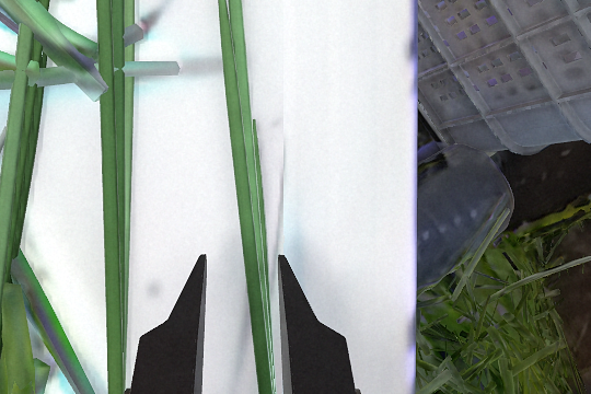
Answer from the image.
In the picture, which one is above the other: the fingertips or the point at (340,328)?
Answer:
The fingertips.
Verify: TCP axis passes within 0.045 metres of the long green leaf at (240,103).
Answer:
Yes.
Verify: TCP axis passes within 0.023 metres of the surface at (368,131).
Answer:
No.
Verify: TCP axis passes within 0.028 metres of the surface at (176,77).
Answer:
No.
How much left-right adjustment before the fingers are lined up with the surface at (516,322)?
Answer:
Right 0.252 metres.
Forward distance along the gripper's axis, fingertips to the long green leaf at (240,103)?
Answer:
0.038 metres.
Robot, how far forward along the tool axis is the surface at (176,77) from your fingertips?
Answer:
0.044 metres.
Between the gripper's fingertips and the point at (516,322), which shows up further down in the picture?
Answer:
The point at (516,322).
